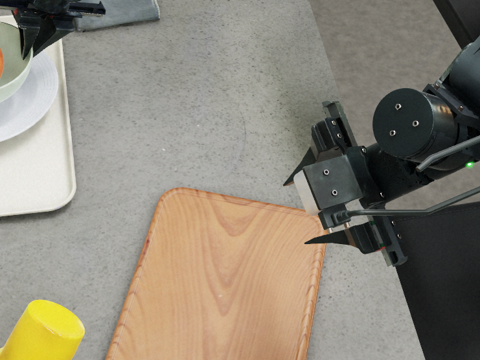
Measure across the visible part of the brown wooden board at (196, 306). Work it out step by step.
True size ≈ 21.5 cm
Edge pixels: (127, 294), (311, 328)
Size in the image = sqrt((311 - 127)^2 + (328 - 294)^2) = 187 px
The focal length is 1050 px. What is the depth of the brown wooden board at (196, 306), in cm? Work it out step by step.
Depth = focal length * true size / size in the image = 1050 * 21.5 / 187 = 120.7 cm
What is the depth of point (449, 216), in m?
2.019
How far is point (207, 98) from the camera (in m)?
1.473
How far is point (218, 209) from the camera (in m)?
1.308
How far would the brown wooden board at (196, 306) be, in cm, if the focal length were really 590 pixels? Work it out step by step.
Depth = focal length * true size / size in the image = 590 * 21.5 / 187 = 67.8 cm
